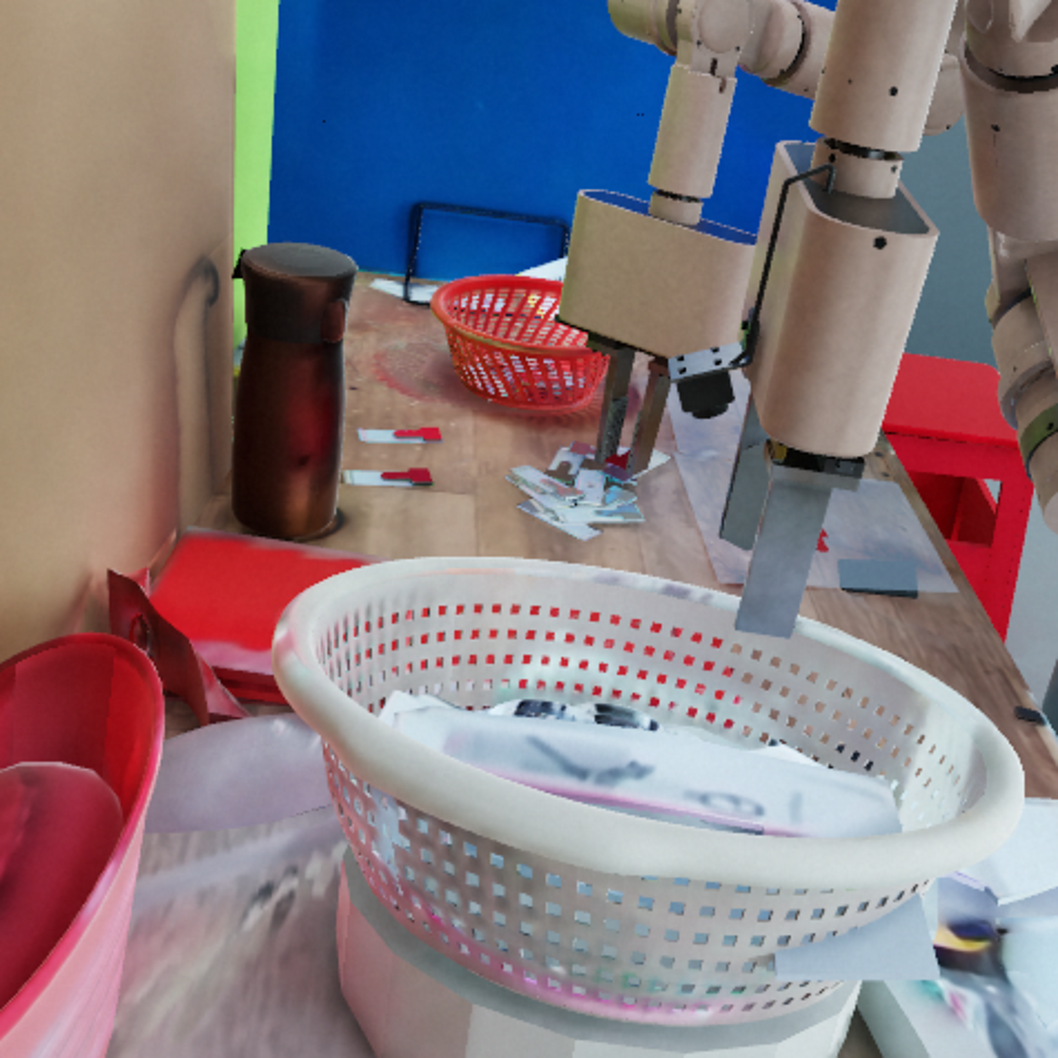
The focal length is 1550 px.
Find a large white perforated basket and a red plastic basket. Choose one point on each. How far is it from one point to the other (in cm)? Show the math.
Large white perforated basket: at (471, 818), depth ~ 53.2 cm
Red plastic basket: at (462, 290), depth ~ 134.5 cm
Gap in the image plane ~ 29.7 cm
Depth gap = 134.5 - 53.2 = 81.3 cm
Distance = sqrt(gap in the image plane**2 + depth gap**2) = sqrt(29.7**2 + 81.3**2) = 86.6 cm
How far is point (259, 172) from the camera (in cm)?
128.2
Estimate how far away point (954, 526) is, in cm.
249.8
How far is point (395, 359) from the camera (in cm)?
134.9
